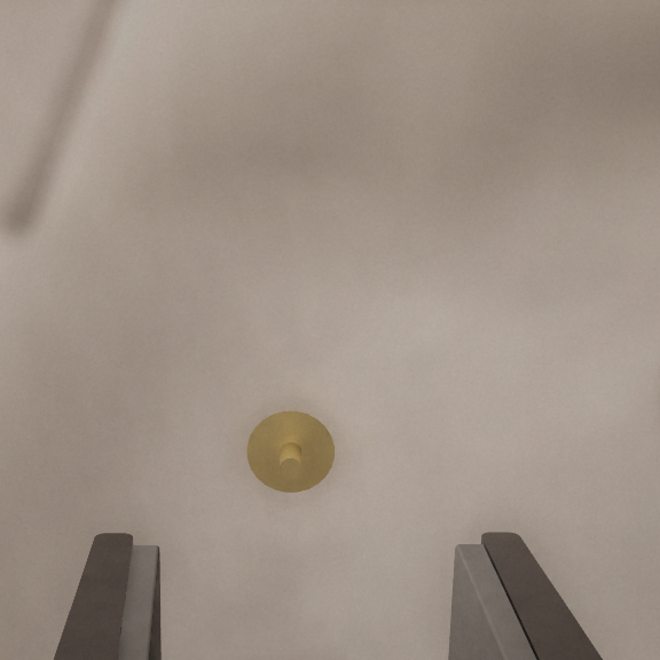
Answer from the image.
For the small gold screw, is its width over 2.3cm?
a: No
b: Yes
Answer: a
